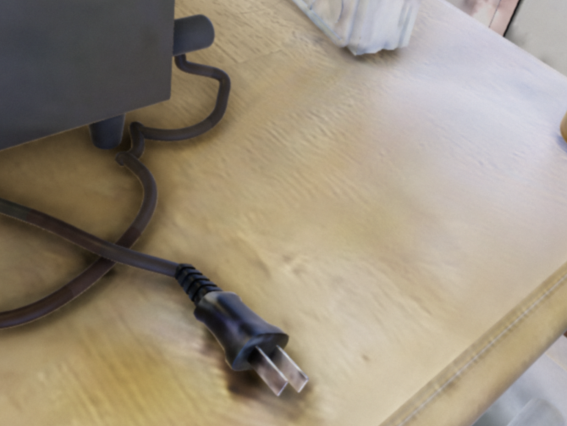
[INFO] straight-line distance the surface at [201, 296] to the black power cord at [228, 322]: 1.8 cm
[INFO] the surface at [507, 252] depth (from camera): 29.3 cm
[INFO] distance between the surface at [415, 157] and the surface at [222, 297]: 14.8 cm
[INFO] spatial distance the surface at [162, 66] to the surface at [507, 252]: 17.7 cm
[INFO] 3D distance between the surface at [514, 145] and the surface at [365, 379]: 18.2 cm
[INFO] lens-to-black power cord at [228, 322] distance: 22.1 cm
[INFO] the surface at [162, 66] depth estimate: 27.7 cm
